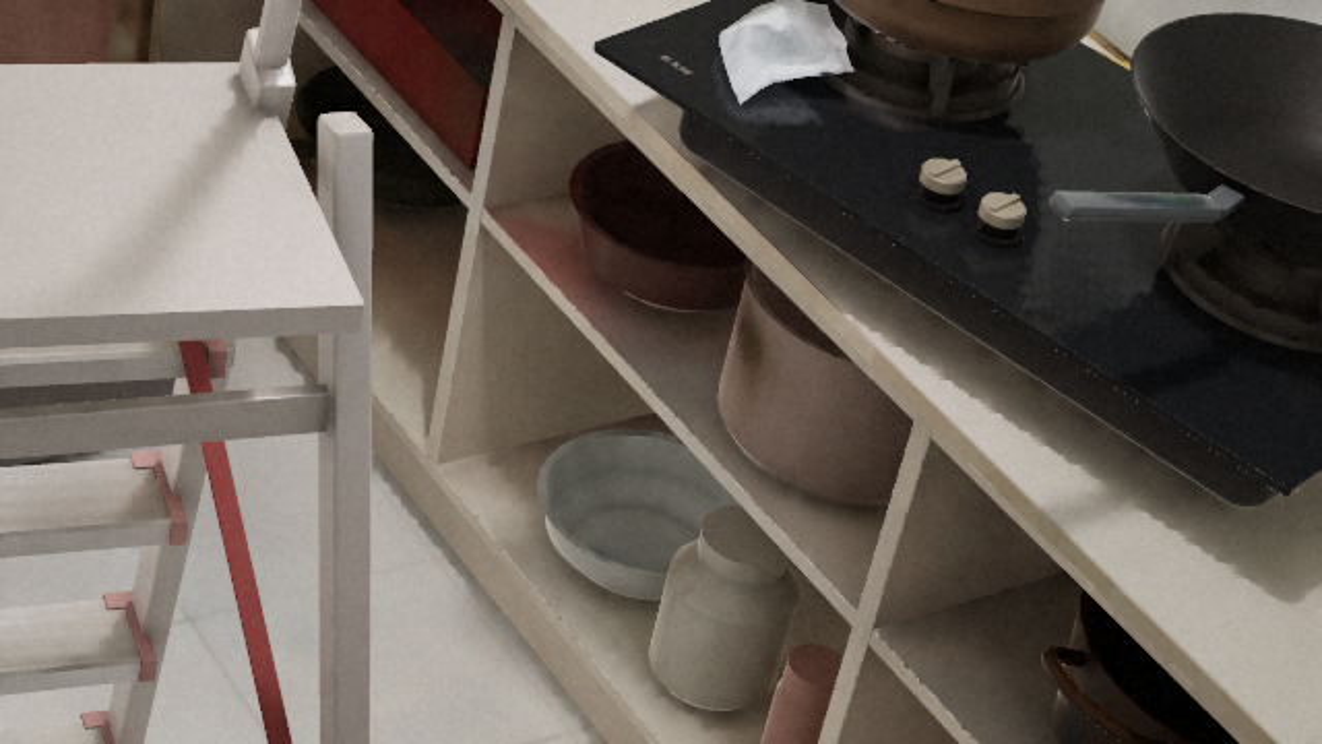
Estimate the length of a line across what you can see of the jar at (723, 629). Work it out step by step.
Actual span ≈ 13.3 cm
Edge pixels: (659, 611), (784, 647)
Apparent span = √((784 − 659)² + (647 − 611)²) = 130 px
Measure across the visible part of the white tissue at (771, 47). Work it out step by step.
Actual span ≈ 10.8 cm
Edge pixels: (723, 61), (838, 29)
Apparent span = √((838 − 723)² + (61 − 29)²) = 119 px
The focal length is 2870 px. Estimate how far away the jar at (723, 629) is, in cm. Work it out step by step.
Depth = focal length × actual span ÷ apparent span = 2870 × 13.3 ÷ 130 = 293.6 cm
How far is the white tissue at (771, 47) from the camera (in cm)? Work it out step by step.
Depth = focal length × actual span ÷ apparent span = 2870 × 10.8 ÷ 119 = 260.5 cm
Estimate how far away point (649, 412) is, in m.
3.349
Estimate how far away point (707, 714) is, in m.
2.952
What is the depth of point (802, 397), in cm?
263.9
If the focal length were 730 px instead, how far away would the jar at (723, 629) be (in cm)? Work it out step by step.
Depth = focal length × actual span ÷ apparent span = 730 × 13.3 ÷ 130 = 74.7 cm
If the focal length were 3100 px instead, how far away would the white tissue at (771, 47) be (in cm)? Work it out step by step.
Depth = focal length × actual span ÷ apparent span = 3100 × 10.8 ÷ 119 = 281.3 cm
